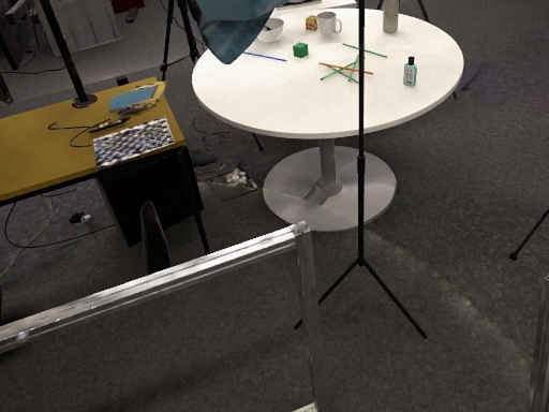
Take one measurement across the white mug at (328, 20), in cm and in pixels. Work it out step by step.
Physical size ≈ 12.6 cm
Opposite edges: (328, 11), (330, 36)
Size in pixels = √((330 - 328)² + (36 - 11)²) = 25 px
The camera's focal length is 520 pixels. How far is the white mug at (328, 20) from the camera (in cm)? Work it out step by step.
Depth = focal length · physical size / size in pixels = 520 · 12.6 / 25 = 262.1 cm
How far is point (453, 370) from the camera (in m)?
1.921
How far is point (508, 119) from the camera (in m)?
3.080
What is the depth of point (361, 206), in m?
1.816
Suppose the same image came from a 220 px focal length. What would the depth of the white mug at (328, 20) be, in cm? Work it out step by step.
Depth = focal length · physical size / size in pixels = 220 · 12.6 / 25 = 110.9 cm
